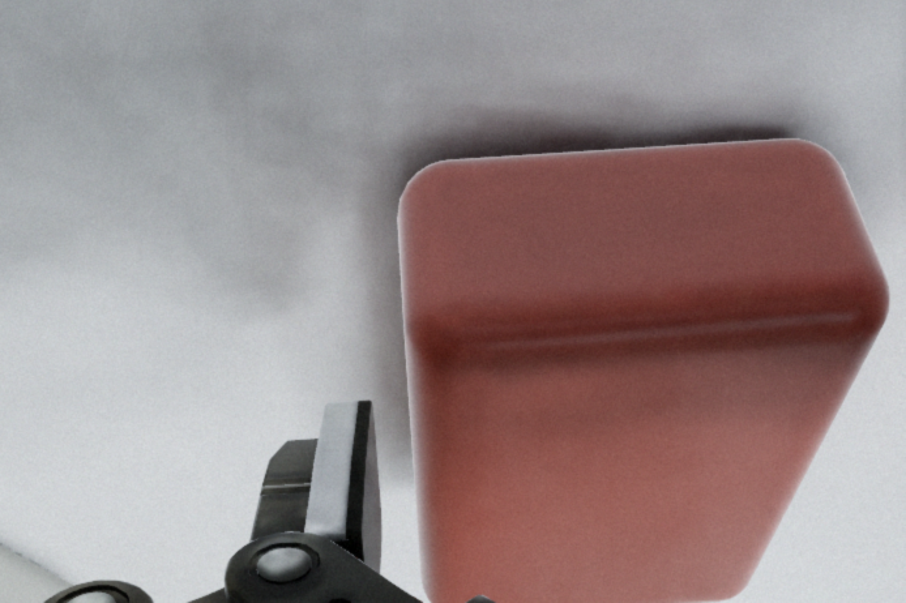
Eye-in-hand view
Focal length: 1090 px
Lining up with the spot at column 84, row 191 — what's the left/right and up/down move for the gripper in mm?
86mm left; 33mm up

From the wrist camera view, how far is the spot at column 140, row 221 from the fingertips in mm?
approx. 84mm

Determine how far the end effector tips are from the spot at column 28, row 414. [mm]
approx. 119mm

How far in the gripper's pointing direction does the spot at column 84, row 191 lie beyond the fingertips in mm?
approx. 8mm

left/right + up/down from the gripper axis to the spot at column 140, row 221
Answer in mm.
79mm left; 27mm up

